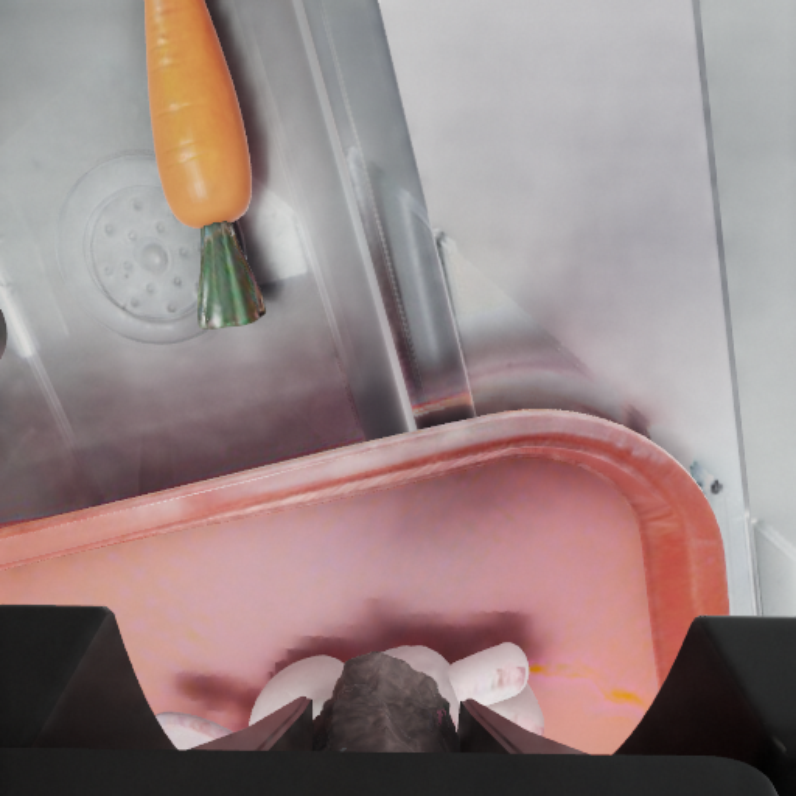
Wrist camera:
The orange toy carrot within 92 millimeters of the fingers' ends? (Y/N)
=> N
